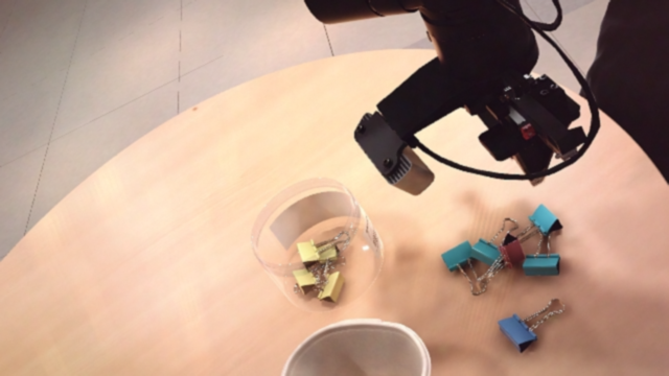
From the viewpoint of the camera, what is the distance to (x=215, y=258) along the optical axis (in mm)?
716

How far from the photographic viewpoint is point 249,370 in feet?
1.967

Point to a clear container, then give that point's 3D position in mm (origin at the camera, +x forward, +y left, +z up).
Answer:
(332, 269), at (569, 1, -66)

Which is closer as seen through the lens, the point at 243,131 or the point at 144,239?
the point at 144,239

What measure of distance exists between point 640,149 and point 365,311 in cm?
26.4

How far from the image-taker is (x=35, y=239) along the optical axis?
88.6 cm

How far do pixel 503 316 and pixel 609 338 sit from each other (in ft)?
0.256

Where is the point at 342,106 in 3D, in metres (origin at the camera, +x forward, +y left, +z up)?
(0.801, -0.009, 0.093)

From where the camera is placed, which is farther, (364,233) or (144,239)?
(144,239)

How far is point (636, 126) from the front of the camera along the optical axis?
2.774 ft

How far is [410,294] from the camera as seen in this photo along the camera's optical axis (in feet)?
1.910

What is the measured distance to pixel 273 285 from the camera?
655 millimetres

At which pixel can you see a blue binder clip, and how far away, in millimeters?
(526,334), 505 millimeters

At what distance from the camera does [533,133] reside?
432mm

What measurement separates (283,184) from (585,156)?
12.12 inches

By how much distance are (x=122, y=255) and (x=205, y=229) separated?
107 millimetres

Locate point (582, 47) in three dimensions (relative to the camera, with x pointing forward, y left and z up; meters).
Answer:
(1.874, -0.660, 0.374)

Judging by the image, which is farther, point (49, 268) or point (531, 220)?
point (49, 268)

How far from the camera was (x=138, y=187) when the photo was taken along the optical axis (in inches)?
34.12
